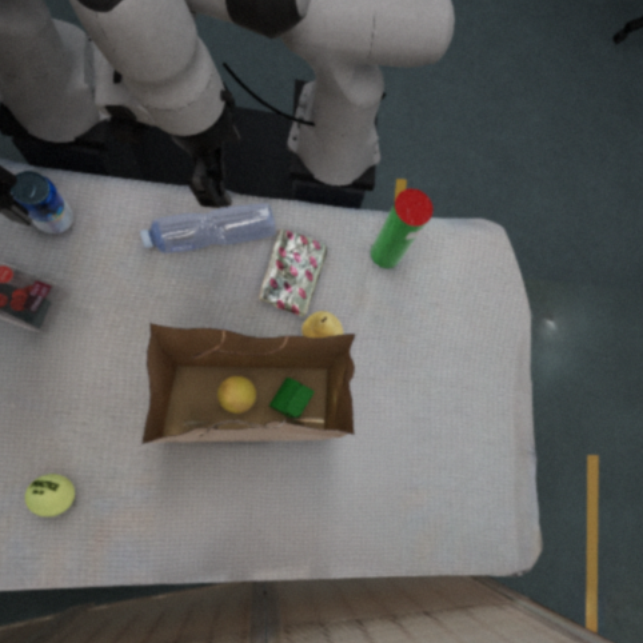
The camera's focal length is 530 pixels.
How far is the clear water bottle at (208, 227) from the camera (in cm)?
92.0
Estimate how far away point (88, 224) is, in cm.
95.0
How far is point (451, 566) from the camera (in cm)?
102.1
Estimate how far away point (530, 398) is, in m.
1.117
